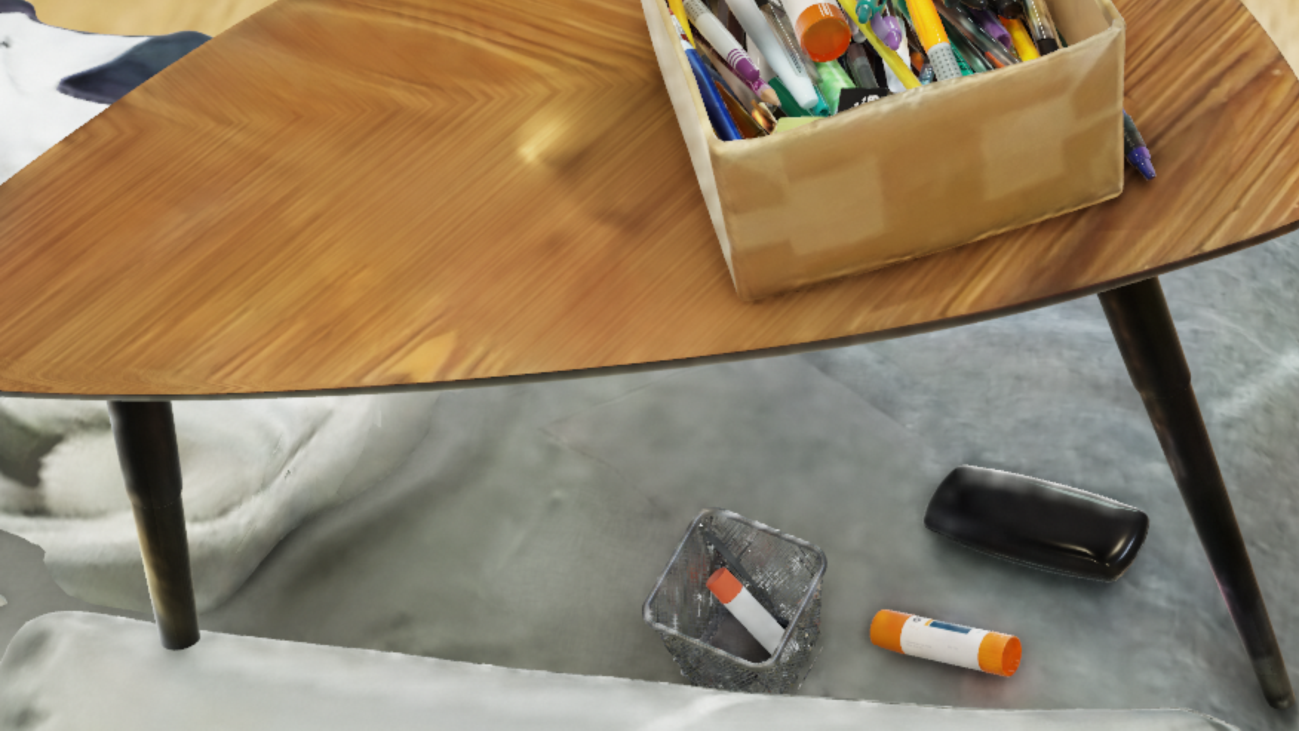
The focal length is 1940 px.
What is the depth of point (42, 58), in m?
1.843
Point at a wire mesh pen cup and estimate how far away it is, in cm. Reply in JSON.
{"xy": [725, 639], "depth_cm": 134.8}
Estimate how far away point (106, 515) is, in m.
1.456
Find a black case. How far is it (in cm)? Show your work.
Location: (1003, 500)
Edges: (931, 497), (1141, 550)
Size in the image = sqrt((1141 - 931)^2 + (550 - 497)^2) = 217 px
Real size ≈ 15.9 cm
Depth = focal length * real size / size in the image = 1940 * 15.9 / 217 = 142.1 cm
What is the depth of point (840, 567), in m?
1.374
